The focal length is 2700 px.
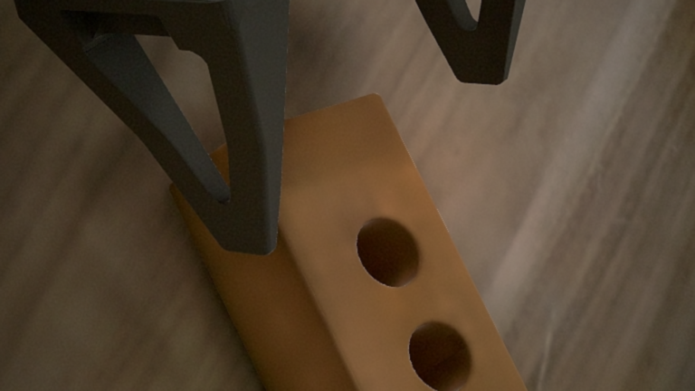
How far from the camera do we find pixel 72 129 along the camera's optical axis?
660mm

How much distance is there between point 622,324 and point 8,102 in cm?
19.0

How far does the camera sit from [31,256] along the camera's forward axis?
0.638 metres

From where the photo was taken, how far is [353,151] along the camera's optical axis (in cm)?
66.8

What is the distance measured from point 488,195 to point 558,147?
0.034 m

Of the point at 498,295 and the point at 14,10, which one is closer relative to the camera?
the point at 14,10

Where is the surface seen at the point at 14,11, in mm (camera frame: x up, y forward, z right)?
(45, 664, -82)

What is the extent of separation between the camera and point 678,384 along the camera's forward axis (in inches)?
29.31

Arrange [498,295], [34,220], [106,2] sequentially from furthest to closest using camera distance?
1. [498,295]
2. [34,220]
3. [106,2]

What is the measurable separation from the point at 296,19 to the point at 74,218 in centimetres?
10.0

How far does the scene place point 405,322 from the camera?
655mm

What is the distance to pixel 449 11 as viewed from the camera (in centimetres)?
68.8

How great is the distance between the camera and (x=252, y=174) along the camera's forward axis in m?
0.605

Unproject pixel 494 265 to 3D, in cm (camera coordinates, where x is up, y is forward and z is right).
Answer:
(-1.9, 72.3, 3.9)

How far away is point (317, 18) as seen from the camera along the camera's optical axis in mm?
721

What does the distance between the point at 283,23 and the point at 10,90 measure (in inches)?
3.91

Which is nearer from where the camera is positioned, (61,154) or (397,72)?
(61,154)

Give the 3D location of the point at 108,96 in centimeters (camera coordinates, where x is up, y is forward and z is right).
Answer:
(2.3, 61.3, -5.4)

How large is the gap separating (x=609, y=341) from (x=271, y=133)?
0.172 meters

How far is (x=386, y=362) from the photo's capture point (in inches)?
25.47

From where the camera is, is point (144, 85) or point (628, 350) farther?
point (628, 350)

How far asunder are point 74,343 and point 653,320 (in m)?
0.188

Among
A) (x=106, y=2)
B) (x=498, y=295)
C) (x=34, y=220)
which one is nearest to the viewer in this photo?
(x=106, y=2)
